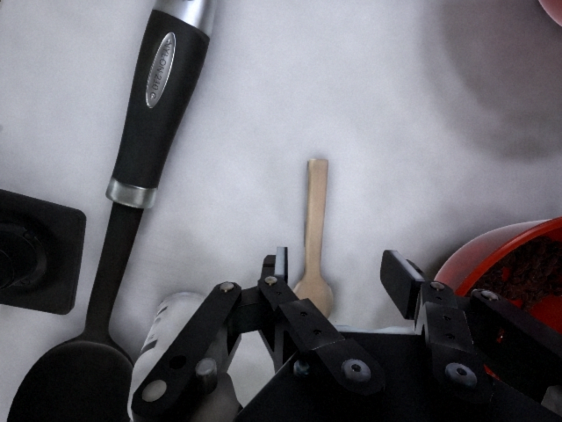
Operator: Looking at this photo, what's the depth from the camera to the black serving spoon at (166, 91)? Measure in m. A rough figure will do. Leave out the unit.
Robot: 0.14
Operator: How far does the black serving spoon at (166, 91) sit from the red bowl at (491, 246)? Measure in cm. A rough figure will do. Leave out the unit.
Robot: 20
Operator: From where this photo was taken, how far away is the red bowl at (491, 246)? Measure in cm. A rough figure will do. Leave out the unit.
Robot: 16
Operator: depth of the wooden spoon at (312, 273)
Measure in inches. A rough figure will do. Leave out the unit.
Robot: 8
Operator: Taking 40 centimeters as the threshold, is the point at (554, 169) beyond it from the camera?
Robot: Nope.
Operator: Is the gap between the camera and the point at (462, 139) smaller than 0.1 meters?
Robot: Nope.
